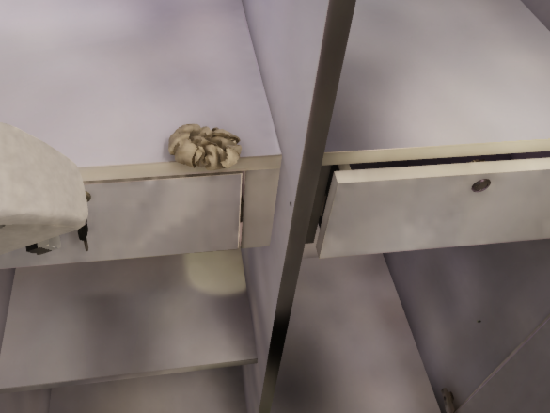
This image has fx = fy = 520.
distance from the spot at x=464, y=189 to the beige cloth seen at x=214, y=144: 35.0 centimeters
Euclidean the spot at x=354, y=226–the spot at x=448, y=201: 13.4 centimeters
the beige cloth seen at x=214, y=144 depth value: 62.1 centimeters
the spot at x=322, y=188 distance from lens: 72.1 centimeters
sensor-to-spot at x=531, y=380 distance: 102.6 centimeters
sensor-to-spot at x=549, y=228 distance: 83.4 centimeters
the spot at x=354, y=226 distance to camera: 74.5 centimeters
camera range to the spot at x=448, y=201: 73.8 centimeters
